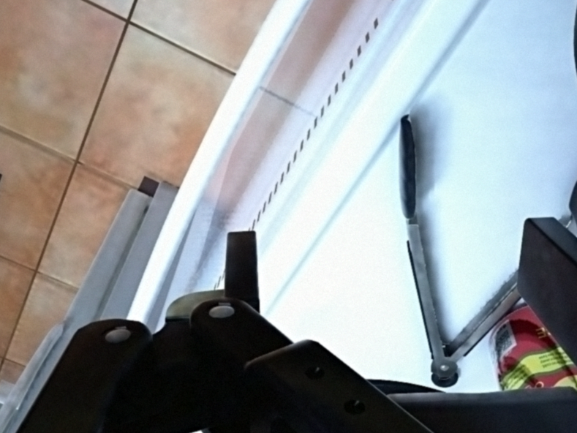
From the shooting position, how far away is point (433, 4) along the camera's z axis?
299mm

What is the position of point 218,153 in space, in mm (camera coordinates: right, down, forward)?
(-46, -41, 424)

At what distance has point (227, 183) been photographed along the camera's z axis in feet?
2.45

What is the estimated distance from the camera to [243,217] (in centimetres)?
52.1

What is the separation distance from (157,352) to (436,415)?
5.0cm

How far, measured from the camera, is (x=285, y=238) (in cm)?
37.6

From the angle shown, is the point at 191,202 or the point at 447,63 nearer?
the point at 447,63

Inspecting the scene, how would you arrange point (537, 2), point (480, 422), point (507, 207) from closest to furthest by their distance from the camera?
point (480, 422) < point (537, 2) < point (507, 207)

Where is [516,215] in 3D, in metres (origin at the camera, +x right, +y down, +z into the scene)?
(0.127, -0.001, 0.364)

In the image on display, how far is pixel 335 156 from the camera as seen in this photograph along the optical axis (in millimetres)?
345

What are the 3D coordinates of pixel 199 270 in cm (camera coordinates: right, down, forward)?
(-8.8, 5.4, 63.6)

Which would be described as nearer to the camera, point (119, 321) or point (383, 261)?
point (119, 321)

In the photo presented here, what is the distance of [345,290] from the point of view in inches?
15.78

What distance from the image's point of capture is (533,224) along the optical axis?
0.522 feet

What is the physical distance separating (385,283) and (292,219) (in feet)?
0.24

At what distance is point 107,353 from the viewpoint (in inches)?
4.19

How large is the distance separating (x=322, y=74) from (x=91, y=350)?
15.35 inches

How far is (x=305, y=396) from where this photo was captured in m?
0.09

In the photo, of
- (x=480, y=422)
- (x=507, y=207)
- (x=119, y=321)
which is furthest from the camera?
(x=507, y=207)

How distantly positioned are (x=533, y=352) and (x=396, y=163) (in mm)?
128

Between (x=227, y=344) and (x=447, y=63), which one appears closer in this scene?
(x=227, y=344)

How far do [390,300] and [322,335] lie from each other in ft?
0.17

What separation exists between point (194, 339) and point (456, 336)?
32.2 centimetres
